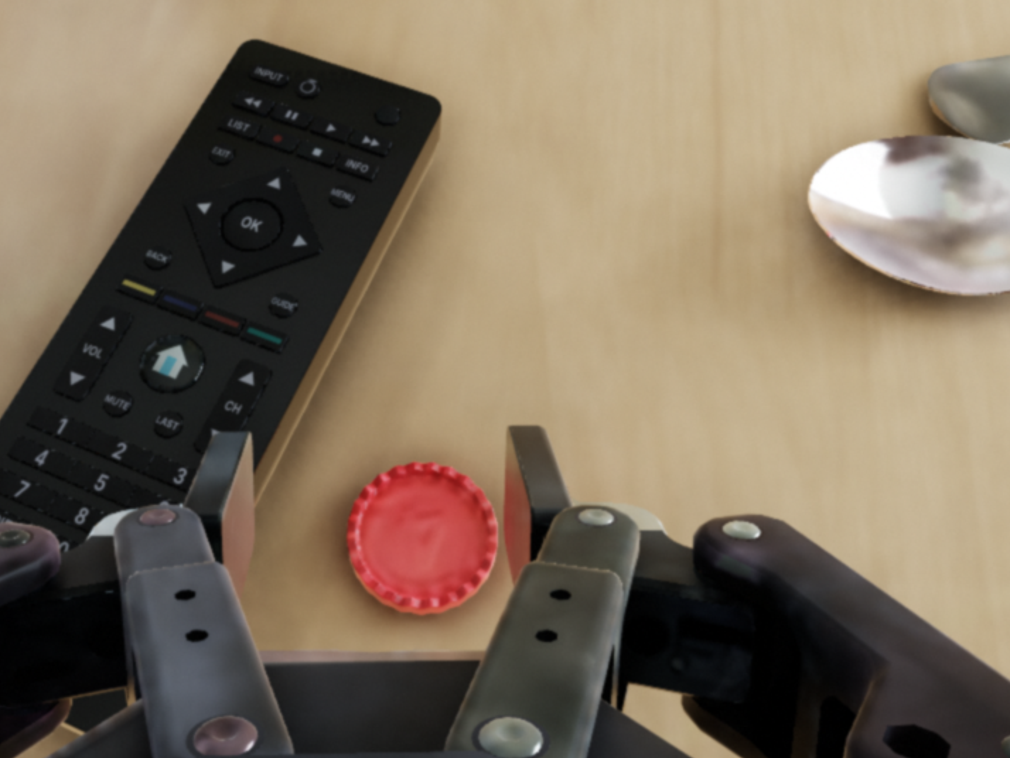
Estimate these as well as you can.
**Question:** The red disc at column 418, row 509 is how far from the camera? Roughly is fine.
**Answer:** It's roughly 10 inches from the lens.

**Question:** The silver spoon is how far from the camera? Roughly is fine.
**Answer:** It's roughly 11 inches from the lens.

**Question:** Before the grasp: does the red disc at column 418, row 509 fit within a 2 inches grip aperture? Return a boolean.
**Answer:** True

